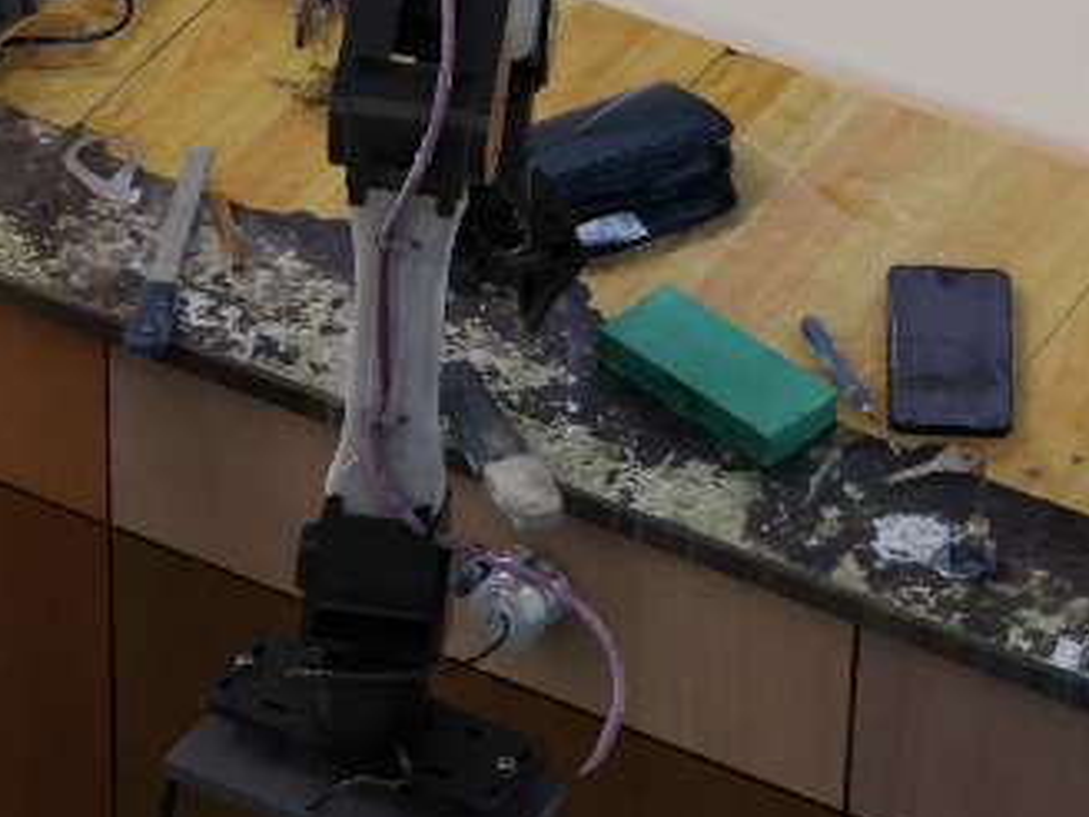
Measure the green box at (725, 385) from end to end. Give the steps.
Real size ~ 15.4 cm
Opposite edges: (614, 316), (816, 442)
Size in pixels = sqrt((816 - 614)**2 + (442 - 316)**2) = 238 px
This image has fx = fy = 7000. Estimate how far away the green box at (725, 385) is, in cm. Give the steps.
Distance from the camera = focal length * real size / size in pixels = 7000 * 15.4 / 238 = 452.9 cm
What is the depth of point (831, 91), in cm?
463.8
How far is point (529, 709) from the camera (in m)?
4.42
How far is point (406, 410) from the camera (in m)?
3.94
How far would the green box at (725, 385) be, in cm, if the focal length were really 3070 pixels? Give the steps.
Distance from the camera = focal length * real size / size in pixels = 3070 * 15.4 / 238 = 198.6 cm
